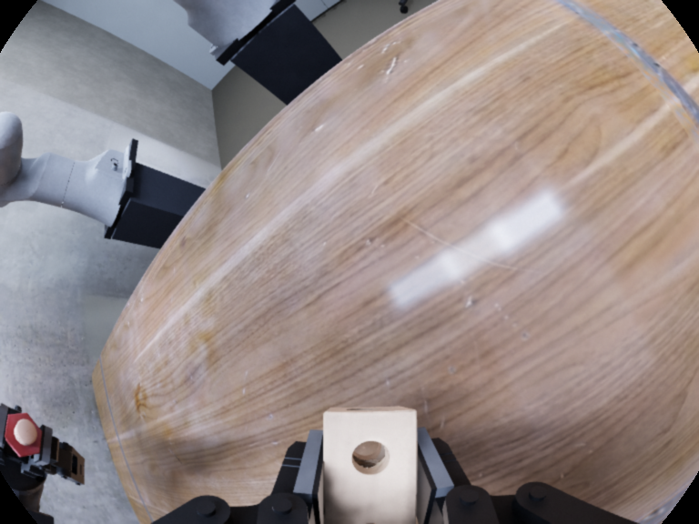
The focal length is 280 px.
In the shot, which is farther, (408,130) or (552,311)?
(408,130)

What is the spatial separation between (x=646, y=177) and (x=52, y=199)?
842 millimetres

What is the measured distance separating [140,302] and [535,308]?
485 mm

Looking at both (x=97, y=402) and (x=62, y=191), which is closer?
(x=62, y=191)

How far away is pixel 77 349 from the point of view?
0.569m

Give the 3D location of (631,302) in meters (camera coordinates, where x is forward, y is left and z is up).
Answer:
(0.098, -0.155, -0.022)

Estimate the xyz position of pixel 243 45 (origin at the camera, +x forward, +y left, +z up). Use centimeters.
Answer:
(34.0, 17.3, 35.3)

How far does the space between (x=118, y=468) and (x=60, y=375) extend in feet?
1.089

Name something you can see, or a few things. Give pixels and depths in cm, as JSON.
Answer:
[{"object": "wooden block", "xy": [388, 489], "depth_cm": 6.6}]

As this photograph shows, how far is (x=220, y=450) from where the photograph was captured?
0.225 meters

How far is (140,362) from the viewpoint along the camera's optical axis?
338 millimetres

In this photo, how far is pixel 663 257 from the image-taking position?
88 millimetres

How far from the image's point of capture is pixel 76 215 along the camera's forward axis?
73.8 cm

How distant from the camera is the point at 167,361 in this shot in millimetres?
290

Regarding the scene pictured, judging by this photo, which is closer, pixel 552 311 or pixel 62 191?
pixel 552 311

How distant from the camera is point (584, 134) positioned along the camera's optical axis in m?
0.119

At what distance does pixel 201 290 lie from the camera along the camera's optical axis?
0.264 m

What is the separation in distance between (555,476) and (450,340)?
115 mm
